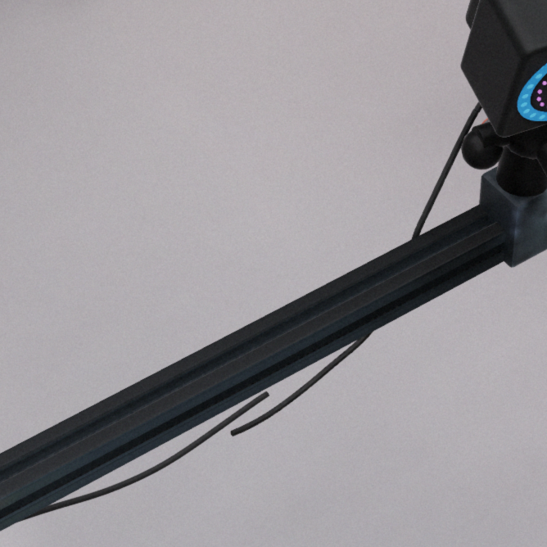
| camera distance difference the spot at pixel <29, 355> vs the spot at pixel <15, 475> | 1.4 m |
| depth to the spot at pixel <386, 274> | 1.9 m |
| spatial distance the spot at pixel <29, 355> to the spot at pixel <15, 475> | 1.4 m |
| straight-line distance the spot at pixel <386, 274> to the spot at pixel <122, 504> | 1.2 m |
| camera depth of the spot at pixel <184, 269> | 3.2 m |
